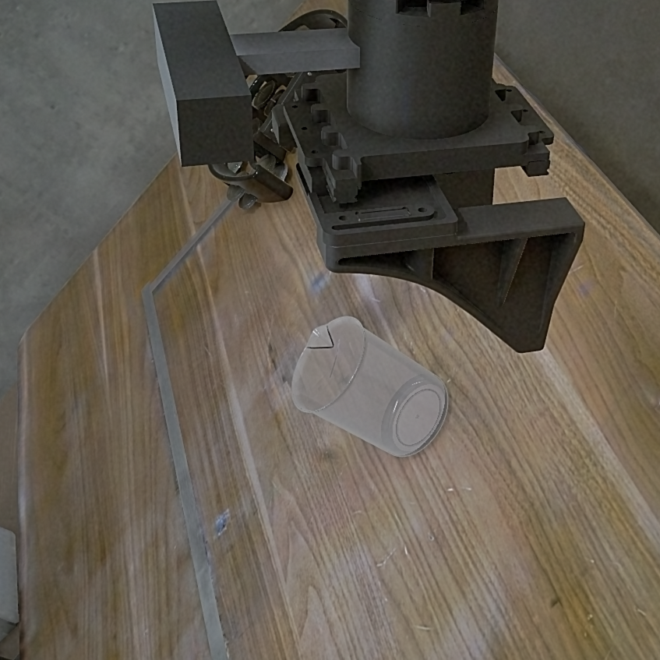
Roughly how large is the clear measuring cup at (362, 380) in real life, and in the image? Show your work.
True span ≈ 11.6 cm
Edge pixels: (302, 352), (444, 420)
Apparent span = √((444 - 302)² + (420 - 352)²) = 157 px
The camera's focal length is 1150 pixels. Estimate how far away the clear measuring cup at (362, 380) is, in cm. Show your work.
Distance from the camera = focal length · true span / apparent span = 1150 · 11.6 / 157 = 85.0 cm
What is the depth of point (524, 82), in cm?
160.3
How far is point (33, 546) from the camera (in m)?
1.233
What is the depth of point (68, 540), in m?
1.183
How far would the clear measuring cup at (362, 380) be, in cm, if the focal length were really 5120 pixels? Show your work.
Distance from the camera = focal length · true span / apparent span = 5120 · 11.6 / 157 = 378.3 cm
